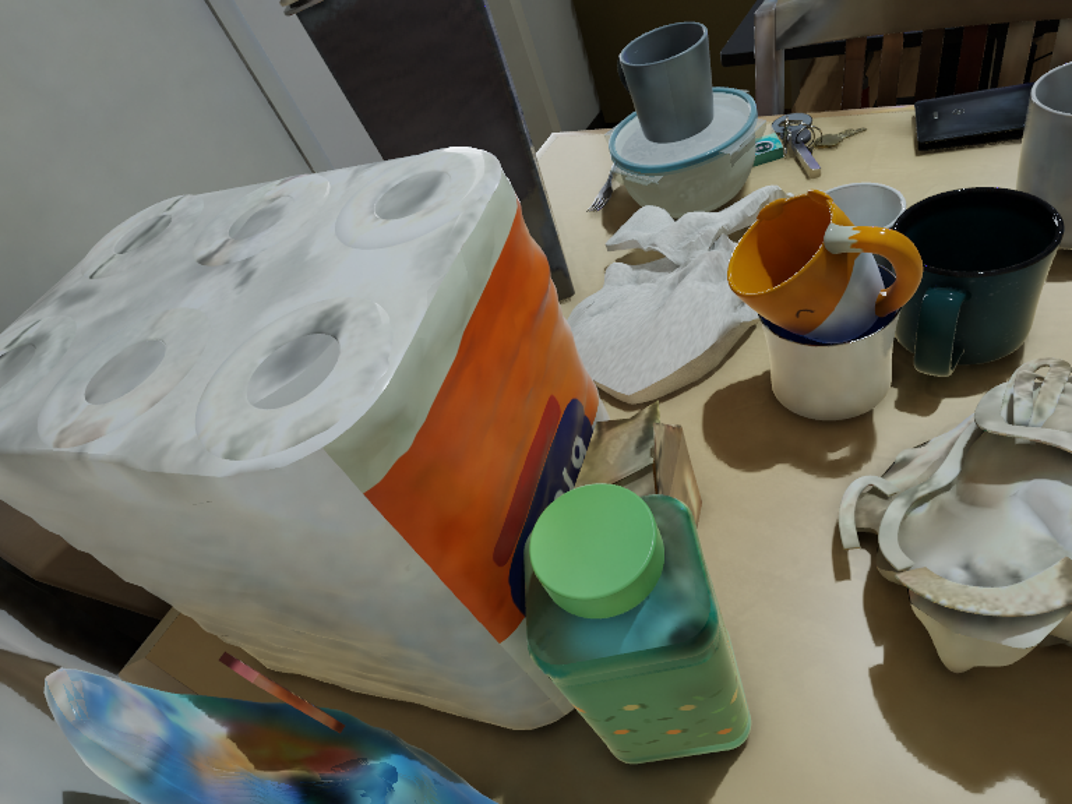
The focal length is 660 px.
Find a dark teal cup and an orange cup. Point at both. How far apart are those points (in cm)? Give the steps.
Dark teal cup: at (966, 303), depth ≈ 46.5 cm
Orange cup: at (820, 302), depth ≈ 43.8 cm
Offset across the image ≈ 11.5 cm
Depth offset = 46.5 - 43.8 = 2.7 cm
Straight-line distance = sqrt(offset across the image^2 + depth offset^2) = sqrt(11.5^2 + 2.7^2) = 11.8 cm
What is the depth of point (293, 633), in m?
0.403
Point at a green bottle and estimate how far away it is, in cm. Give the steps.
Location: (672, 638)
Opposite edges: (539, 667), (721, 612)
Size in the image = sqrt((721 - 539)^2 + (667 - 612)^2) = 190 px
Real size ≈ 8.4 cm
Depth = focal length * real size / size in the image = 660 * 8.4 / 190 = 29.2 cm
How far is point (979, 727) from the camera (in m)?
0.358
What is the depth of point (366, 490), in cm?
25.1
